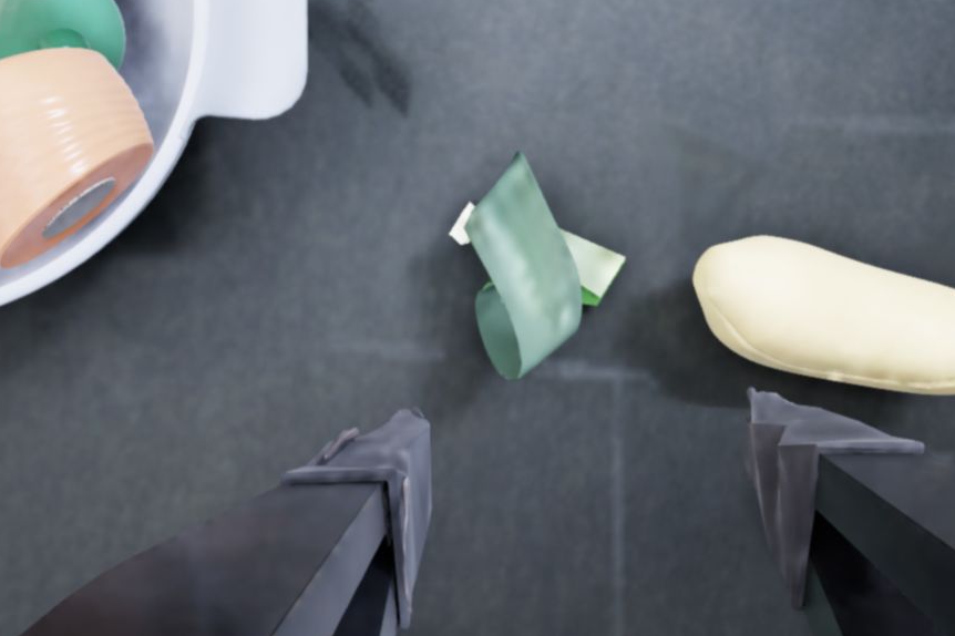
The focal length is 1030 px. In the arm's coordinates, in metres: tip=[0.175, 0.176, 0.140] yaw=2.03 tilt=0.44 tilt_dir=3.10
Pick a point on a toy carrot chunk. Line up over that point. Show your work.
Toy carrot chunk: at (24, 118)
Going straight down, the gripper lands at: (446, 310)
Error right in the image ≈ -0.082 m
Error up in the image ≈ 0.047 m
Image right, in the arm's axes = (cos(yaw), sin(yaw)) = (cos(2.03), sin(2.03)) = (-0.443, 0.896)
Image up, in the arm's axes = (-sin(yaw), cos(yaw)) = (-0.896, -0.443)
Move = error right · image right + error up · image up = -0.082 · (-0.443, 0.896) + 0.047 · (-0.896, -0.443) = (-0.006, -0.094) m
Target = tip + move = (0.175, 0.176) + (-0.006, -0.094) = (0.169, 0.082) m
Distance to move = √((-0.006)² + (-0.094)²) = 0.094 m
Lined up before moving (within 0.02 m)? 0.094 ≥ 0.02, so no
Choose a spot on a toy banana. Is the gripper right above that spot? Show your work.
Toy banana: at (870, 345)
Going straight down, the gripper lands at: (446, 310)
Error right in the image ≈ 0.100 m
Error up in the image ≈ -0.012 m
Image right, in the arm's axes = (cos(yaw), sin(yaw)) = (cos(2.03), sin(2.03)) = (-0.443, 0.896)
Image up, in the arm's axes = (-sin(yaw), cos(yaw)) = (-0.896, -0.443)
Move = error right · image right + error up · image up = 0.100 · (-0.443, 0.896) + (-0.012) · (-0.896, -0.443) = (-0.034, 0.095) m
Target = tip + move = (0.175, 0.176) + (-0.034, 0.095) = (0.141, 0.271) m
Distance to move = √((-0.034)² + 0.095²) = 0.101 m
Lined up (within 0.02 m)? 0.101 ≥ 0.02, so no
